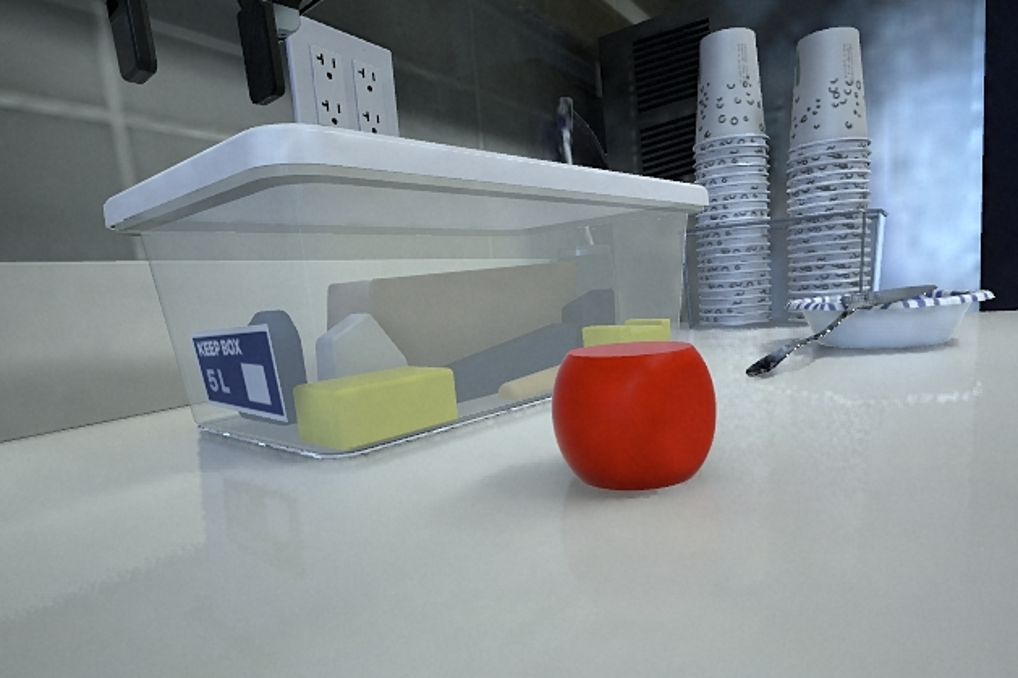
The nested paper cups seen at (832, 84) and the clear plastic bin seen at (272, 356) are 641 mm apart.
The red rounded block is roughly 54 mm across.
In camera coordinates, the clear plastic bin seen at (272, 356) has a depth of 256 mm.
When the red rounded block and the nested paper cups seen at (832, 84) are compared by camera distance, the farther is the nested paper cups.
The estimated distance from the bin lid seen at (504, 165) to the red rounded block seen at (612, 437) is 160 mm.
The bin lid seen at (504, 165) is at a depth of 284 mm.
